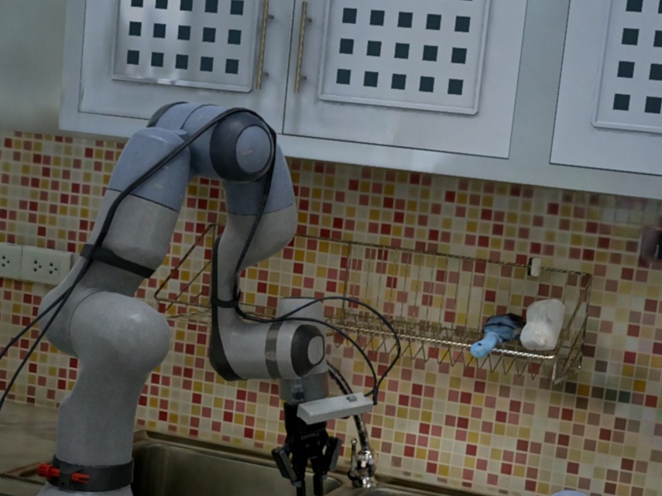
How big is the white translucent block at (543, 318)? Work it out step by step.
Actual size ≈ 9.3 cm
Endpoints: (536, 349), (549, 299)
Apparent size = √((549 - 536)² + (349 - 299)²) = 52 px
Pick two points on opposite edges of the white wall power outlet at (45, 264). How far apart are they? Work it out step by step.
Actual size ≈ 7.4 cm
Endpoints: (43, 283), (48, 249)
Apparent size = √((48 - 43)² + (283 - 249)²) = 34 px
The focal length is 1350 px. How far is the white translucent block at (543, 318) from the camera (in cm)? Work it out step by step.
Distance = focal length × actual size / apparent size = 1350 × 9.3 / 52 = 241.4 cm
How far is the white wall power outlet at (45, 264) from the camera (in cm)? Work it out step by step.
Distance = focal length × actual size / apparent size = 1350 × 7.4 / 34 = 293.8 cm
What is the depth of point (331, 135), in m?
2.296
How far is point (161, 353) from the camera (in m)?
1.901
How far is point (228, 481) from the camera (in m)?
2.713
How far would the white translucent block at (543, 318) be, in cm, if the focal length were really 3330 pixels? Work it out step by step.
Distance = focal length × actual size / apparent size = 3330 × 9.3 / 52 = 595.6 cm
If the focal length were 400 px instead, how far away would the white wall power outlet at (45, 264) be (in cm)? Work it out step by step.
Distance = focal length × actual size / apparent size = 400 × 7.4 / 34 = 87.1 cm
